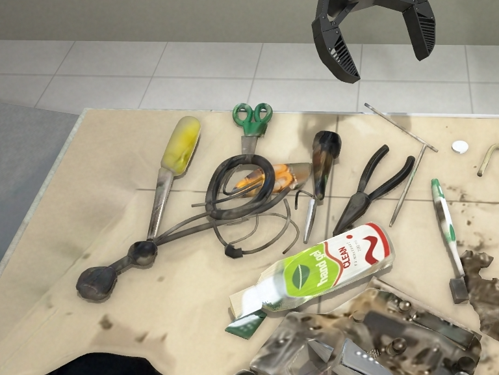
The real-world width of the hand gel bottle at (x=304, y=285) is close to 55 mm.
In the real scene, the hand gel bottle at (x=304, y=285) and the yellow handled screwdriver at (x=184, y=149) are separated by 271 mm, point to point.
The longest visible dimension of the hand gel bottle at (x=304, y=285) is 155 mm.
Seen from the camera, the yellow handled screwdriver at (x=184, y=149) lies at a depth of 793 mm.
